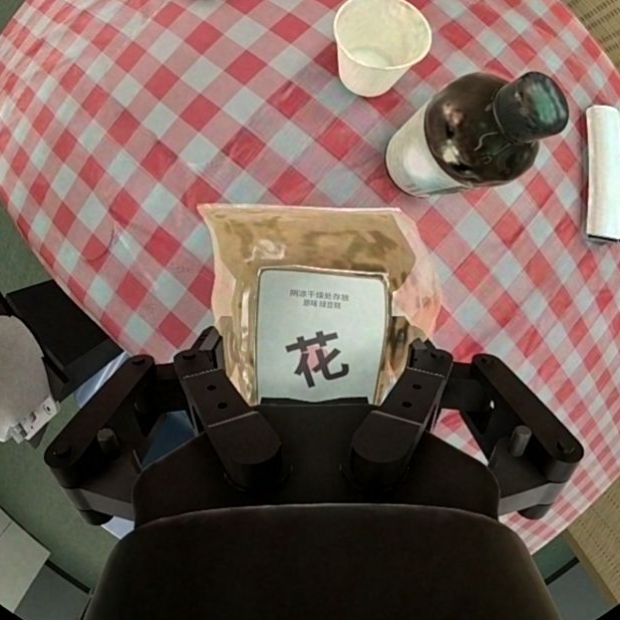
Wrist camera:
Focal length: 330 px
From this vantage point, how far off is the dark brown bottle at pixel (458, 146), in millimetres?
It's 130 millimetres away.
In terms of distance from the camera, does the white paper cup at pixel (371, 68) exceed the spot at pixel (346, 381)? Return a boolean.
True
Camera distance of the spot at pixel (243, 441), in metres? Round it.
0.06 metres.
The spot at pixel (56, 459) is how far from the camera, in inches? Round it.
2 inches from the camera.
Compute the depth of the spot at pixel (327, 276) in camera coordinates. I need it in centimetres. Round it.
Maybe 11 centimetres.
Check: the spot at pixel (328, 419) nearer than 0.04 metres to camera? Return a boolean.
False
